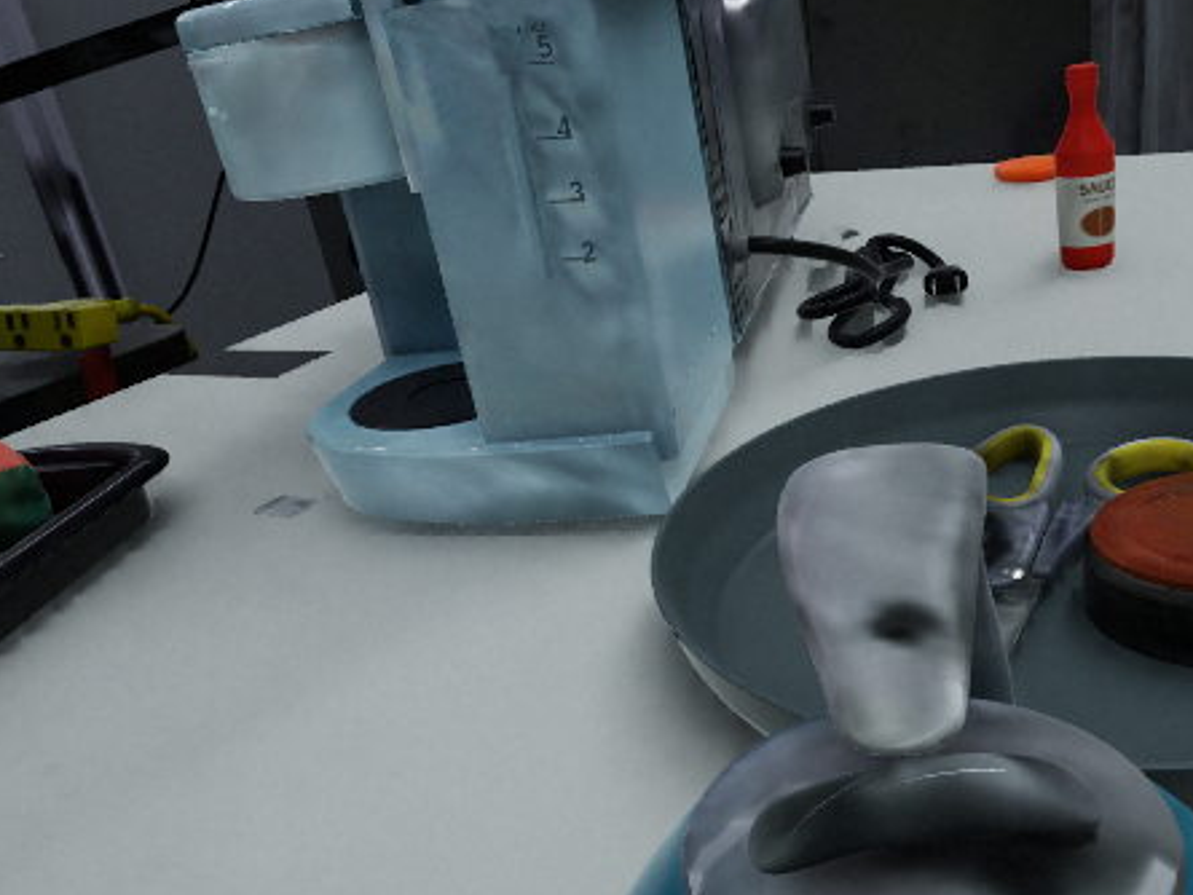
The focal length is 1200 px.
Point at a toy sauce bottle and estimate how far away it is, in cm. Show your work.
Pixel: (1084, 213)
Edges: (1084, 64), (1084, 270)
Apparent span = 270 − 64 = 206 px
Physical span ≈ 11.0 cm
Depth = focal length × physical span / apparent span = 1200 × 11.0 / 206 = 64.1 cm
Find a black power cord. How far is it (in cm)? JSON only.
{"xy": [886, 274], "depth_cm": 67.7}
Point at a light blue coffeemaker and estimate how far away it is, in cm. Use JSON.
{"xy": [572, 218], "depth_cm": 41.2}
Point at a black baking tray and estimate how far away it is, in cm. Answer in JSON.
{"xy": [63, 553], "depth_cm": 49.2}
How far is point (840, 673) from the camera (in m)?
0.128
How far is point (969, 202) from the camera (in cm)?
88.9
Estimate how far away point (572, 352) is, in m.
0.433
